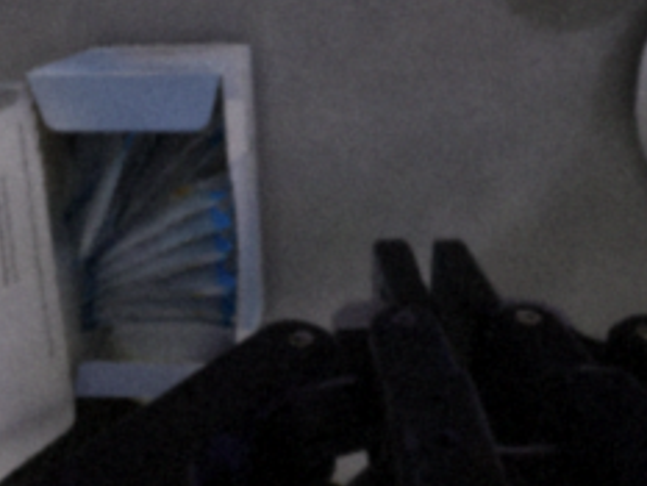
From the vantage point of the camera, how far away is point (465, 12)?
0.311 m

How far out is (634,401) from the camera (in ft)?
0.323

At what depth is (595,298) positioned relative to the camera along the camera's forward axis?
1.183 feet

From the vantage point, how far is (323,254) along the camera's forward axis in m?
0.354

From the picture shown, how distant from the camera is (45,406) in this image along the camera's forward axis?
0.281m

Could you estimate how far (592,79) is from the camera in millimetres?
321

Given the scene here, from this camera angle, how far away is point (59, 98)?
0.244 meters

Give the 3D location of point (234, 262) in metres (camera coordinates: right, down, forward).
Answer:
(-0.040, 0.008, 0.324)

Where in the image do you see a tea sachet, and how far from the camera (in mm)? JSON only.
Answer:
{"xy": [123, 234], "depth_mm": 268}

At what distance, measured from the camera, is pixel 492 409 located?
133 millimetres

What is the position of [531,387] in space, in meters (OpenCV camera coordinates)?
(0.031, 0.021, 0.110)
